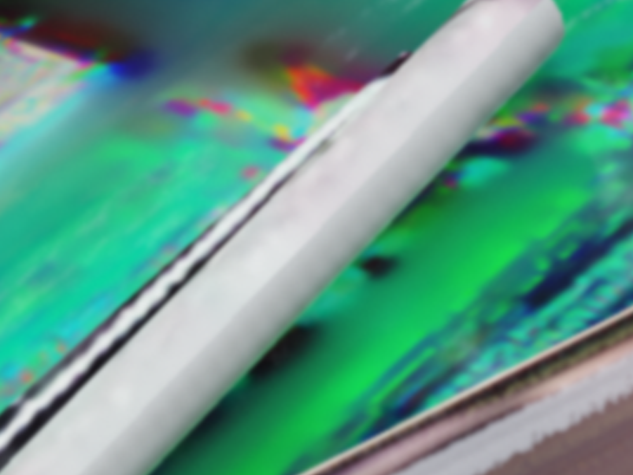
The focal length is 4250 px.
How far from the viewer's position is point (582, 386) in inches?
15.04

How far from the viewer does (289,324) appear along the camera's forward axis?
0.584 m

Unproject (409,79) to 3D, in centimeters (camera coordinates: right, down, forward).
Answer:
(1.3, -2.2, 60.4)

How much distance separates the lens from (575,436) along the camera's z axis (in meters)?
0.378

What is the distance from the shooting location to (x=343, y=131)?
599mm

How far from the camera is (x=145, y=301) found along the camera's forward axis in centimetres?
59.5

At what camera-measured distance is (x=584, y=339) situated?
390 millimetres

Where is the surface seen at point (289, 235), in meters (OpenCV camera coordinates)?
(-0.004, 0.000, 0.583)

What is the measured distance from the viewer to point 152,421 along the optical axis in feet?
1.849

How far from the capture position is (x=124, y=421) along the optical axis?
561 mm

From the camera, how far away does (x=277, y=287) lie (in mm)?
579
